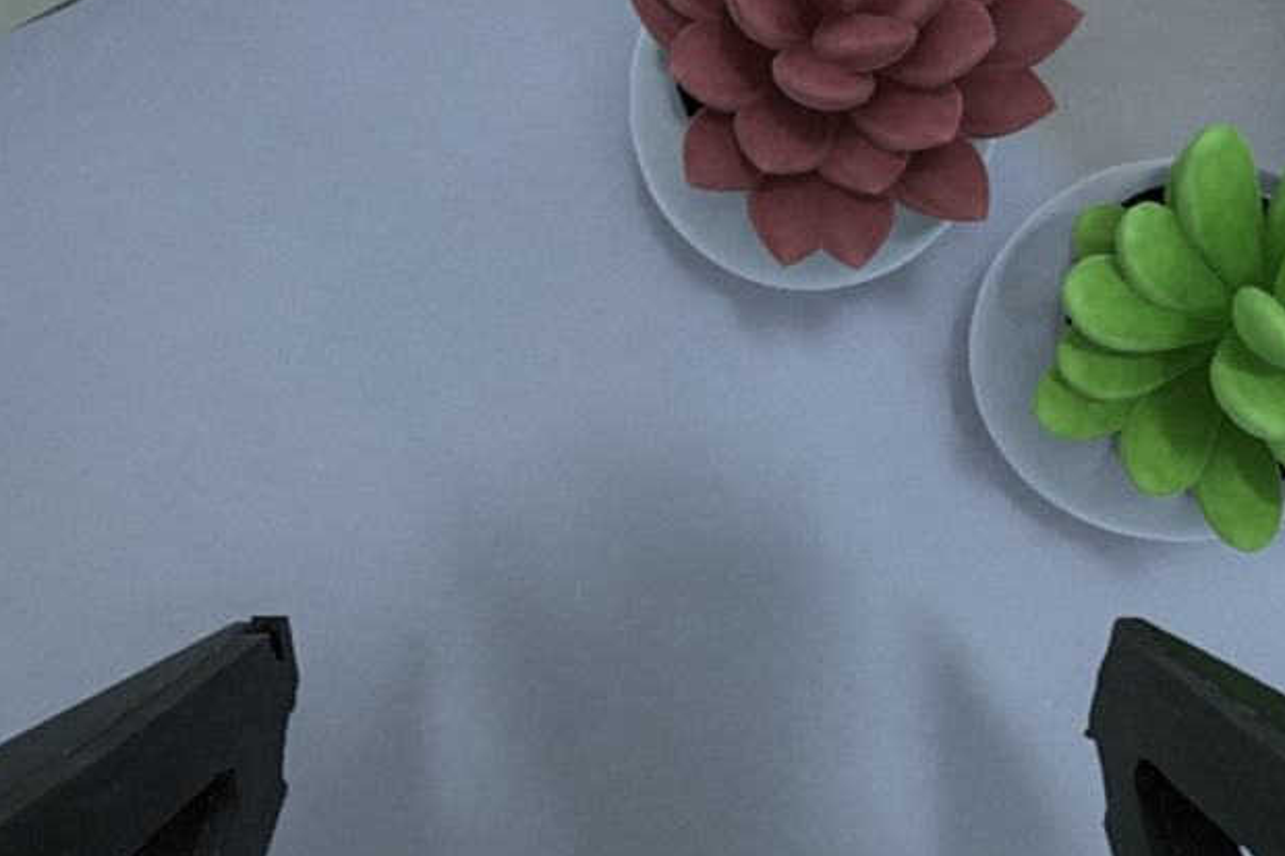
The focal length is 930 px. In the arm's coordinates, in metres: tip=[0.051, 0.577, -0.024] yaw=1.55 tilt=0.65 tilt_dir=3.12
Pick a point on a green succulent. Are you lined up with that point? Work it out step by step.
Green succulent: at (1201, 361)
Spot straight below the gripper: (697, 611)
Gap right in the image ≈ 0.073 m
Gap up in the image ≈ 0.040 m
Image right, in the arm's axes = (cos(yaw), sin(yaw)) = (cos(1.55), sin(1.55)) = (0.021, 1.000)
Image up, in the arm's axes = (-sin(yaw), cos(yaw)) = (-1.000, 0.021)
Move = gap right * image right + gap up * image up = 0.073 * (0.021, 1.000) + 0.040 * (-1.000, 0.021) = (-0.038, 0.074) m
Goal = tip + move = (0.051, 0.577) + (-0.038, 0.074) = (0.013, 0.651) m
Distance to move = sqrt((-0.038)^2 + 0.074^2) = 0.083 m
Lined up (within 0.02 m)? 0.083 >= 0.02, so no
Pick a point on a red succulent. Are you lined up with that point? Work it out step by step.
Red succulent: at (763, 75)
Spot straight below the gripper: (697, 611)
Gap right in the image ≈ 0.008 m
Gap up in the image ≈ 0.079 m
Image right, in the arm's axes = (cos(yaw), sin(yaw)) = (cos(1.55), sin(1.55)) = (0.021, 1.000)
Image up, in the arm's axes = (-sin(yaw), cos(yaw)) = (-1.000, 0.021)
Move = gap right * image right + gap up * image up = 0.008 * (0.021, 1.000) + 0.079 * (-1.000, 0.021) = (-0.079, 0.010) m
Goal = tip + move = (0.051, 0.577) + (-0.079, 0.010) = (-0.028, 0.587) m
Distance to move = sqrt((-0.079)^2 + 0.010^2) = 0.080 m
Lined up (within 0.02 m)? 0.080 >= 0.02, so no
